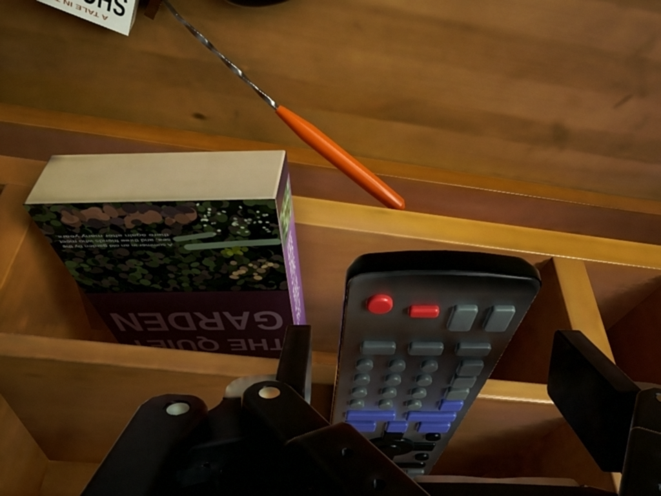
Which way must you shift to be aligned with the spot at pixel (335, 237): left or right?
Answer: Left
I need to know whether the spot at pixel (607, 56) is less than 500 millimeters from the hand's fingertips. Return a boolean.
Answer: True
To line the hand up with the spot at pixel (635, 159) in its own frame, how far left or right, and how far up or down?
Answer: Right by 21.6 centimeters / up by 2.3 centimeters
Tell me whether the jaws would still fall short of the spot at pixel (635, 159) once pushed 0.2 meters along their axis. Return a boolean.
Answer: True
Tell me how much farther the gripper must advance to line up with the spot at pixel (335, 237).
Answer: 11.5 centimeters
